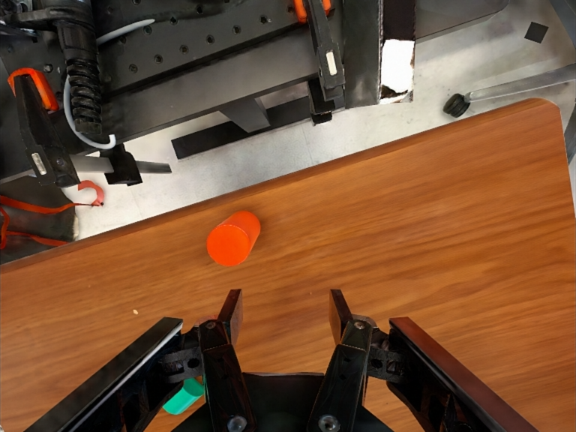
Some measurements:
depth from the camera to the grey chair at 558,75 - 75.8 centimeters.
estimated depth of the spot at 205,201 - 24.9 centimeters.
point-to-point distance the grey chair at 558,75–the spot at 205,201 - 105.2 centimeters.
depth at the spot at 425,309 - 25.1 centimeters.
